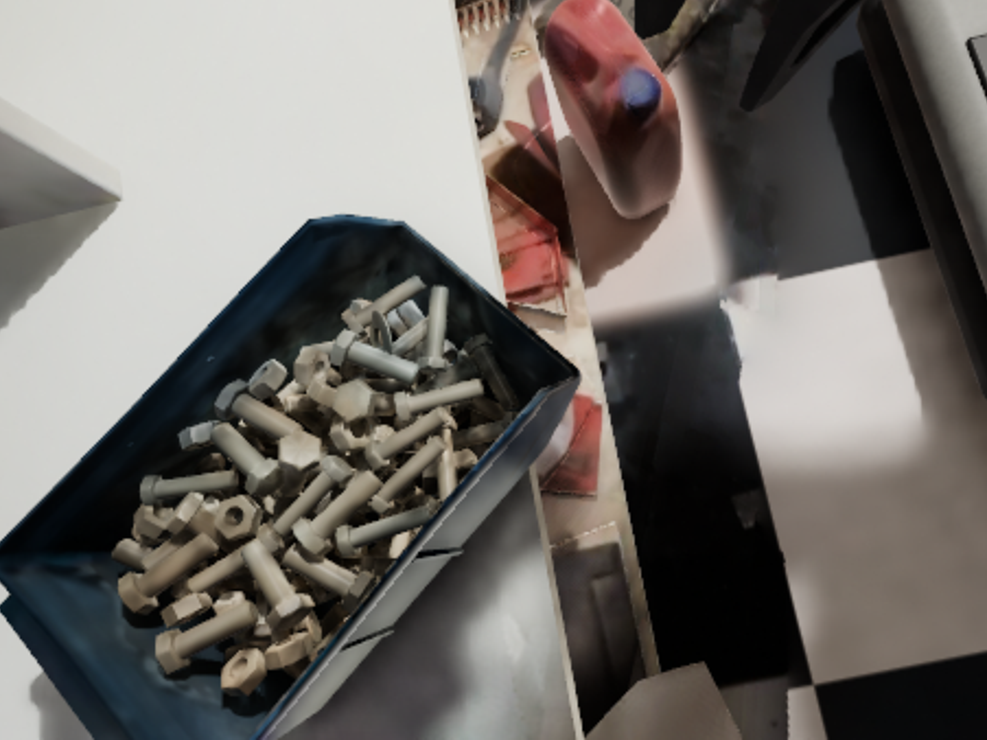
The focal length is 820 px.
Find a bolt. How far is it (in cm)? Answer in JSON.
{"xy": [156, 493], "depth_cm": 28.4}
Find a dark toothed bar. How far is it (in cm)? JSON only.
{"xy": [462, 3], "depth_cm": 102.1}
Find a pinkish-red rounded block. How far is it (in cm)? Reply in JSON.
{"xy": [611, 82], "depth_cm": 76.6}
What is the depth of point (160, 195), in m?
0.38
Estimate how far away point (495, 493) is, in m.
0.30
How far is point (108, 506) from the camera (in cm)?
28.6
